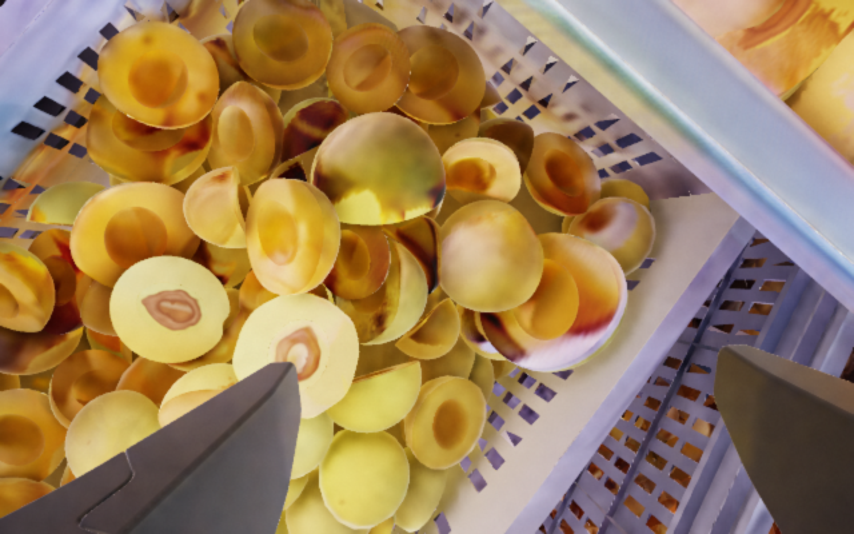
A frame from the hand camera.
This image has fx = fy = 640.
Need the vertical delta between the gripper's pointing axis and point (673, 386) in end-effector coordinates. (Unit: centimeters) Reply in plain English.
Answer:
I'd say 19.1 centimeters down.
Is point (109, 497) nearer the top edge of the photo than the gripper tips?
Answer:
Nope.
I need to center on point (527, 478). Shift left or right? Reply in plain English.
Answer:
Should be right.
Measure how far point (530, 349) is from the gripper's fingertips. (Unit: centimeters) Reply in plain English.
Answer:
I'd put it at 27.5 centimeters.
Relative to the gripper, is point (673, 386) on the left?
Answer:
Nope.
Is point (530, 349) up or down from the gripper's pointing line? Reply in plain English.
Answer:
It's down in the gripper's frame.
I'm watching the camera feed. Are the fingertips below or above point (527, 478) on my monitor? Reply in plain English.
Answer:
In the picture, the fingertips are above point (527, 478).
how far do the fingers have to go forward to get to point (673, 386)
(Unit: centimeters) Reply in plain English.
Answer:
31.9 centimeters forward.
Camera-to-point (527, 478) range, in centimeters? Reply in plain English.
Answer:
35.2 centimeters, roughly.
